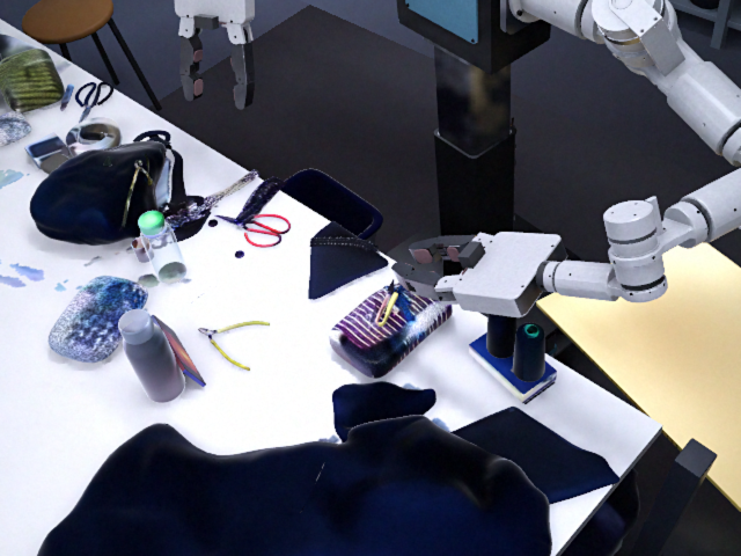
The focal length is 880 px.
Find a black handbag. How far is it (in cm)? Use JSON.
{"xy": [75, 206], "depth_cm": 185.7}
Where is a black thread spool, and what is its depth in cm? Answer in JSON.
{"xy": [532, 358], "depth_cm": 149.9}
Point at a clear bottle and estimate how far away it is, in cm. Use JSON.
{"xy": [162, 249], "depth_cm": 177.2}
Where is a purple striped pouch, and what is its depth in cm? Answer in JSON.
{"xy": [430, 314], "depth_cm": 164.3}
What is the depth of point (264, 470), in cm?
147.6
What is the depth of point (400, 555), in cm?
137.4
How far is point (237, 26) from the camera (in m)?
1.662
